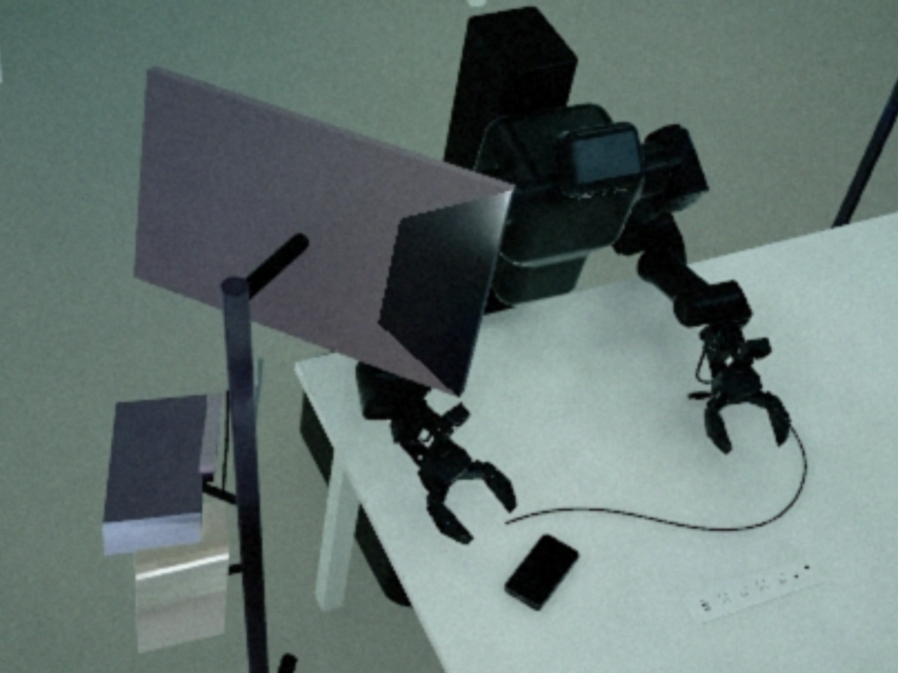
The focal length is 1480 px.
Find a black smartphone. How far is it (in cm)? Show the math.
Pixel: (552, 565)
Endpoints: (524, 559), (559, 585)
Size in pixels = √((559 - 524)² + (585 - 559)²) = 44 px
Real size ≈ 7.9 cm
Depth = focal length · real size / size in pixels = 1480 · 7.9 / 44 = 265.7 cm
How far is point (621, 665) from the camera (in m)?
2.572
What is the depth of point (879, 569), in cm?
277.5
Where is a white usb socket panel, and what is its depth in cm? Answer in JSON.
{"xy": [772, 578], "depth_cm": 272.7}
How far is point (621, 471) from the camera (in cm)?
285.0
